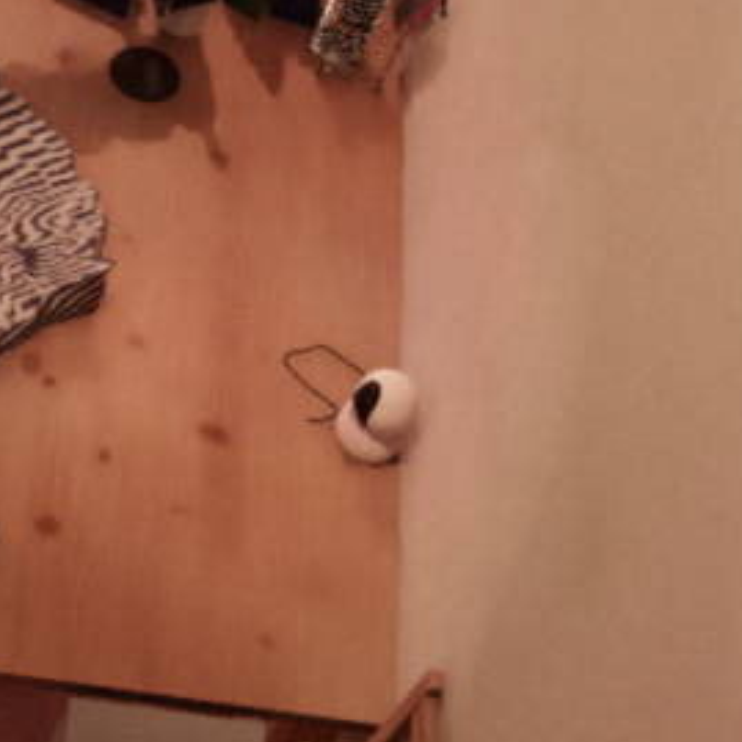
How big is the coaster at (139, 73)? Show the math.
Physical span ≈ 8.9 cm
Opposite edges: (110, 74), (179, 74)
Apparent span = 179 - 110 = 69 px
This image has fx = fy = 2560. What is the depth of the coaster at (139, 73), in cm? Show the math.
Distance = focal length · physical span / apparent span = 2560 · 8.9 / 69 = 330.2 cm
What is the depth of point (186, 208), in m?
3.196
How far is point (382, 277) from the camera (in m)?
3.238
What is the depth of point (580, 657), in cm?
230.9
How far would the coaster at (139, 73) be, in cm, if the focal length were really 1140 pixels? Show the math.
Distance = focal length · physical span / apparent span = 1140 · 8.9 / 69 = 147.0 cm
